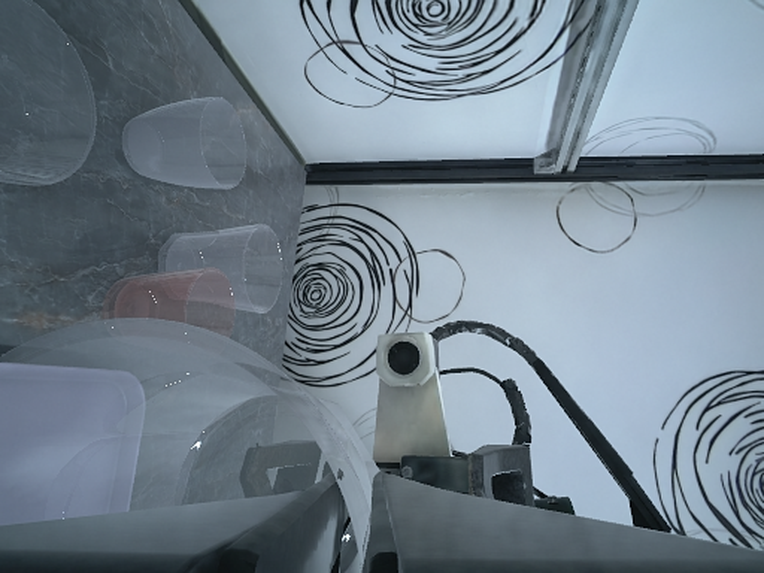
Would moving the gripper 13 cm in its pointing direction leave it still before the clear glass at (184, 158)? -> Yes.
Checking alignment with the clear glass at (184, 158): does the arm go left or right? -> Easy: left.
